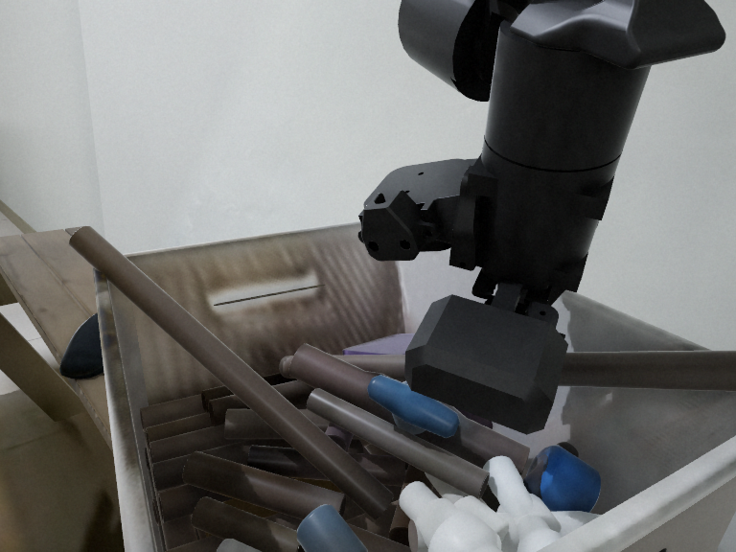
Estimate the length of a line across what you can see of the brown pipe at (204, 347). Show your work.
Actual size ≈ 29.4 cm
Opposite edges: (74, 232), (386, 509)
Apparent size = √((386 - 74)² + (509 - 232)²) = 417 px
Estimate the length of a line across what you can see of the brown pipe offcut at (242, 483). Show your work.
Actual size ≈ 11.5 cm
Opposite edges: (184, 466), (343, 512)
Apparent size = √((343 - 184)² + (512 - 466)²) = 166 px
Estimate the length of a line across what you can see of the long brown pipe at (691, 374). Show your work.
Actual size ≈ 2.0 cm
Opposite edges: (691, 350), (691, 390)
Apparent size = 390 - 350 = 40 px
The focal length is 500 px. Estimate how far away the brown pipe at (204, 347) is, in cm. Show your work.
Depth = focal length · actual size / apparent size = 500 · 29.4 / 417 = 35.3 cm
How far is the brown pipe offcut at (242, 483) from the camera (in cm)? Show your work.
Depth = focal length · actual size / apparent size = 500 · 11.5 / 166 = 34.6 cm
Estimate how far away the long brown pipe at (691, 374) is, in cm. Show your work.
Depth = focal length · actual size / apparent size = 500 · 2.0 / 40 = 25.0 cm
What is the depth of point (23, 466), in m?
1.05
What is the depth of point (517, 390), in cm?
19.4
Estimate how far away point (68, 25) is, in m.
1.46
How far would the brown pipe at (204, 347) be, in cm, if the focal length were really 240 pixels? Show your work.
Depth = focal length · actual size / apparent size = 240 · 29.4 / 417 = 16.9 cm
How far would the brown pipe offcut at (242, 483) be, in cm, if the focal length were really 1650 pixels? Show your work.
Depth = focal length · actual size / apparent size = 1650 · 11.5 / 166 = 114.3 cm
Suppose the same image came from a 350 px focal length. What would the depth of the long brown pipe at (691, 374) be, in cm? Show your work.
Depth = focal length · actual size / apparent size = 350 · 2.0 / 40 = 17.5 cm
